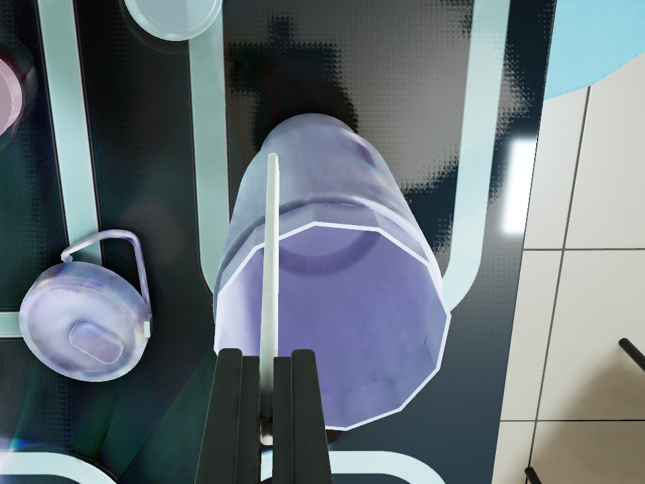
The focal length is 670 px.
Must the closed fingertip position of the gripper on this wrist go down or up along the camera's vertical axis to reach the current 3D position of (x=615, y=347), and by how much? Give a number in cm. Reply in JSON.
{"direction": "down", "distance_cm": 19.0}

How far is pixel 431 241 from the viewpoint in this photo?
0.485 meters

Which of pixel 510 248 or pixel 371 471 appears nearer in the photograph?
pixel 510 248

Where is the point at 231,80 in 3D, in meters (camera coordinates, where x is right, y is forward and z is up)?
(-0.060, 0.435, 0.106)

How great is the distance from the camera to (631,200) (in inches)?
51.26

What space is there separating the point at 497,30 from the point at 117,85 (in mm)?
248

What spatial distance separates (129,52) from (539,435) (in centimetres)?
133.8

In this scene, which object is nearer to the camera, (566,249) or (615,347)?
(566,249)

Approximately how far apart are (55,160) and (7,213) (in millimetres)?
54

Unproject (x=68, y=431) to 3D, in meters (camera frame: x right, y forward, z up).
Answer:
(-0.205, 0.529, -0.153)

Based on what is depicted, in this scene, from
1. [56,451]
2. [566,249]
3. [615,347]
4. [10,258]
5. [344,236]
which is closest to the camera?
[344,236]

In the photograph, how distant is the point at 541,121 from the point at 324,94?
2.934 ft

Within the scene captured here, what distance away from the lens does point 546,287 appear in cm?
136.0

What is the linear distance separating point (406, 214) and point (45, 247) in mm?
314

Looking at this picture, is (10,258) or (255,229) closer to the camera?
(255,229)

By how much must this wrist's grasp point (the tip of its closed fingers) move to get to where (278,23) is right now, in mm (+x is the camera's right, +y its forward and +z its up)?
(-18, 301, 167)

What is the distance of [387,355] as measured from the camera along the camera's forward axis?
28.6cm

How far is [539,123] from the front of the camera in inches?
18.02

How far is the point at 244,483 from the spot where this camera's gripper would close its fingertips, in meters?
0.027

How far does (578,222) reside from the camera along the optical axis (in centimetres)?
131.3

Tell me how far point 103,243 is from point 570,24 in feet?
2.299

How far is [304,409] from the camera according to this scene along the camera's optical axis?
107mm

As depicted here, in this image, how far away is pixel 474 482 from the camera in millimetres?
567

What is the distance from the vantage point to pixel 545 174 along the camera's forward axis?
4.177 ft

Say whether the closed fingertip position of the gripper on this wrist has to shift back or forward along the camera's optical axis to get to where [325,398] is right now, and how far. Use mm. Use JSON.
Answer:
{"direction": "forward", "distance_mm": 148}

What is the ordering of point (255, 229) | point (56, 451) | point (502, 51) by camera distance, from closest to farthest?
point (255, 229) < point (502, 51) < point (56, 451)

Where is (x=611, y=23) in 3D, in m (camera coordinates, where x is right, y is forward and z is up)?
(0.375, 0.897, 0.285)
